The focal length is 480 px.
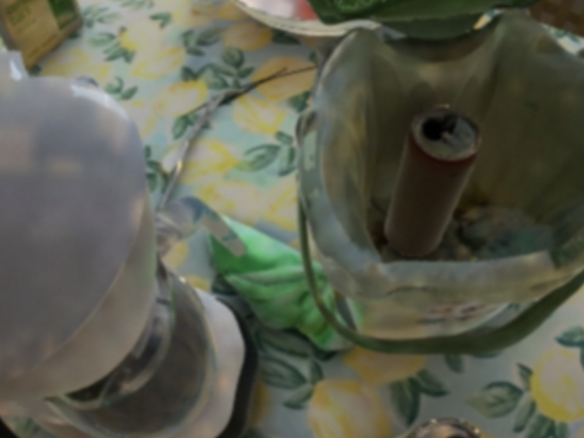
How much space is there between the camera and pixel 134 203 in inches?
6.88

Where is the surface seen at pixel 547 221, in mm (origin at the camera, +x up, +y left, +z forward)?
(-6, -248, 427)

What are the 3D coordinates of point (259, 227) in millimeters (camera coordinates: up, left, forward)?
(-9, 36, 527)

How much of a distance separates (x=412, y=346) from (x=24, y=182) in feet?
0.96

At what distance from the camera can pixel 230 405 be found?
38.3 cm

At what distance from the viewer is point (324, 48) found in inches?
13.36

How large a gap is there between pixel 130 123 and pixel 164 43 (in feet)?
1.85

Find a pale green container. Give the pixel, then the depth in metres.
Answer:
[511, 228], 0.479 metres

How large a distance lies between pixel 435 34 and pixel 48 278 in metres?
0.32

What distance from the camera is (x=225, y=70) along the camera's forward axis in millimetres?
659

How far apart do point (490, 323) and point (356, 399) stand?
15.7cm

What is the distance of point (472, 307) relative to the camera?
13.57 inches

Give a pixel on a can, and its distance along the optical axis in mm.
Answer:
(421,203), 380 mm

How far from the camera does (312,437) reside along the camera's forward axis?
412 mm

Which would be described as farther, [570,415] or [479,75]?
[570,415]

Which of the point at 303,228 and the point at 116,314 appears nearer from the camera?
the point at 116,314

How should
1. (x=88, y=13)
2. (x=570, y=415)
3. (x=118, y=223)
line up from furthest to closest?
(x=88, y=13), (x=570, y=415), (x=118, y=223)

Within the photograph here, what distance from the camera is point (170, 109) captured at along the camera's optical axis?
0.62 metres

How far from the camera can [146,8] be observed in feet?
2.47
